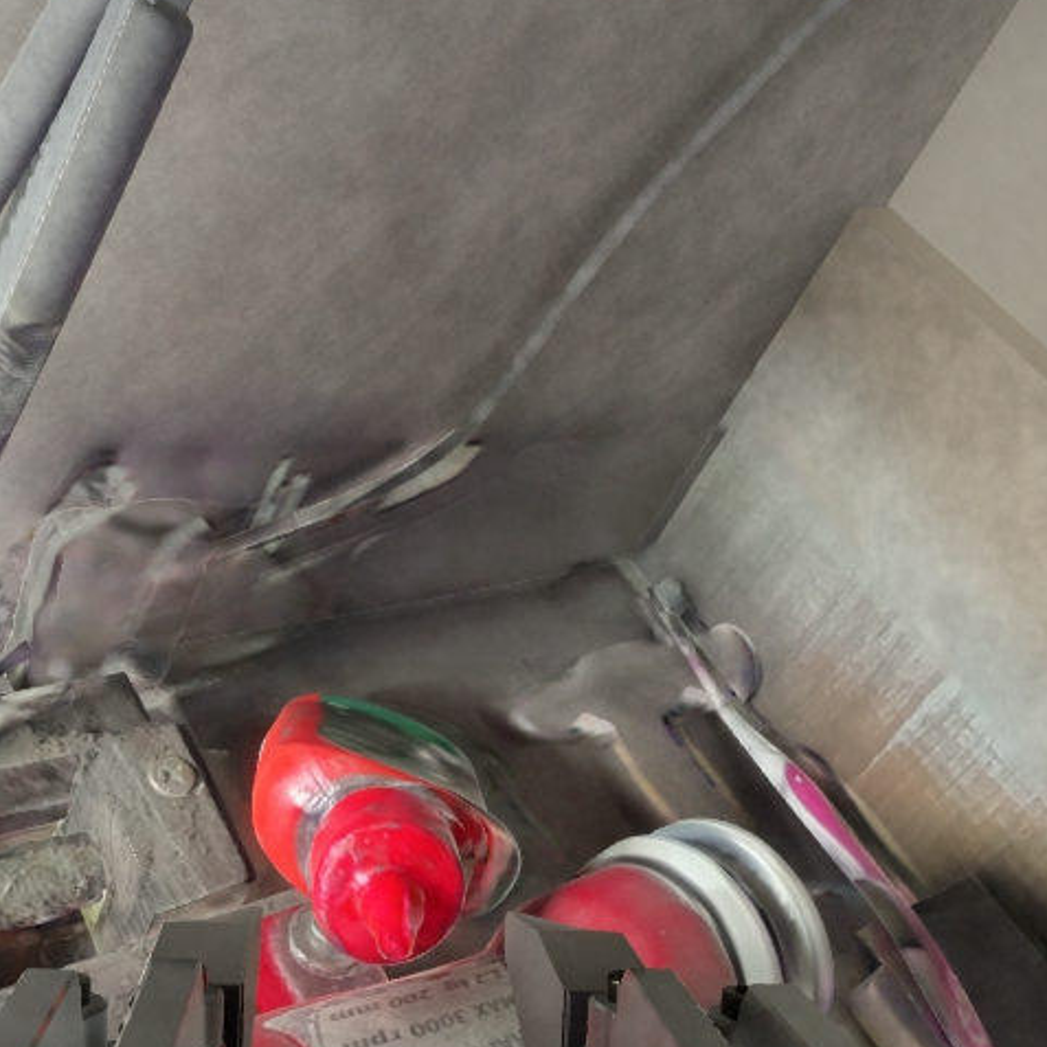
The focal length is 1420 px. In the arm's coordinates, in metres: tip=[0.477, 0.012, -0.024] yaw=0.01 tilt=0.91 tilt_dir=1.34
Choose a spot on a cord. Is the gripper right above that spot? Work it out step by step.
Cord: pixel (775, 55)
Going straight down, the gripper lands at: (375, 939)
Offset right in the image ≈ 0.058 m
Offset up in the image ≈ 0.182 m
Image right, in the arm's axes = (cos(yaw), sin(yaw)) = (cos(0.01), sin(0.01)) = (1.000, 0.010)
Image up, in the arm's axes = (-sin(yaw), cos(yaw)) = (-0.010, 1.000)
Move = offset right · image right + offset up · image up = 0.058 · (1.000, 0.010) + 0.182 · (-0.010, 1.000) = (0.056, 0.183) m
Goal = tip + move = (0.477, 0.012) + (0.056, 0.183) = (0.533, 0.195) m
Length of the move = √(0.056² + 0.183²) = 0.191 m
Lined up (within 0.02 m)? 0.191 ≥ 0.02, so no
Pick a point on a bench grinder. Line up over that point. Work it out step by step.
Bench grinder: pixel (716, 890)
Going straight down, the gripper lands at: (375, 939)
Offset right in the image ≈ 0.070 m
Offset up in the image ≈ 0.027 m
Image right, in the arm's axes = (cos(yaw), sin(yaw)) = (cos(0.01), sin(0.01)) = (1.000, 0.010)
Image up, in the arm's axes = (-sin(yaw), cos(yaw)) = (-0.010, 1.000)
Move = offset right · image right + offset up · image up = 0.070 · (1.000, 0.010) + 0.027 · (-0.010, 1.000) = (0.070, 0.028) m
Goal = tip + move = (0.477, 0.012) + (0.070, 0.028) = (0.547, 0.040) m
Length of the move = √(0.070² + 0.028²) = 0.075 m
Lined up before moving (within 0.02 m)? 0.075 ≥ 0.02, so no
